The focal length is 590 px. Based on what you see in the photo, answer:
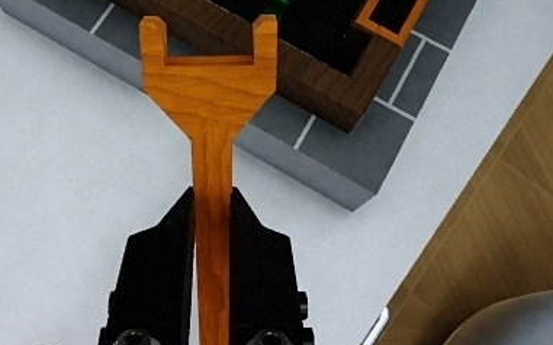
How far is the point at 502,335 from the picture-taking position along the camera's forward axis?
0.794 metres

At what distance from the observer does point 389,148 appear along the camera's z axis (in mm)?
236

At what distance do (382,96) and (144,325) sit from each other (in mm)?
166

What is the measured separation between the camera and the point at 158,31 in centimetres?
12.8

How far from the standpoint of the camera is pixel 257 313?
0.104 m

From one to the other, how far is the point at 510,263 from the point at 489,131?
84.9 centimetres

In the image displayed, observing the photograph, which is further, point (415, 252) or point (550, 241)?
point (550, 241)

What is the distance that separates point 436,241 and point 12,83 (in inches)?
35.45

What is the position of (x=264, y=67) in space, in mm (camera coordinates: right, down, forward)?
(-3, -24, 134)

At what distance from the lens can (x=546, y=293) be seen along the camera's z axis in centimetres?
84.7

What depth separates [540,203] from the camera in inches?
43.18

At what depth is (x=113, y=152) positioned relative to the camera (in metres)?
0.263

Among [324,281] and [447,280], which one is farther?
[447,280]

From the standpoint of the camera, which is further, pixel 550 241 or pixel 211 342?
pixel 550 241

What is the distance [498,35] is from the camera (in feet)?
0.990

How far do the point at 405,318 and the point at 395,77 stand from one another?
839mm

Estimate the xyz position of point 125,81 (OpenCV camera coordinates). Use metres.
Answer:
(-0.071, -0.043, 0.269)
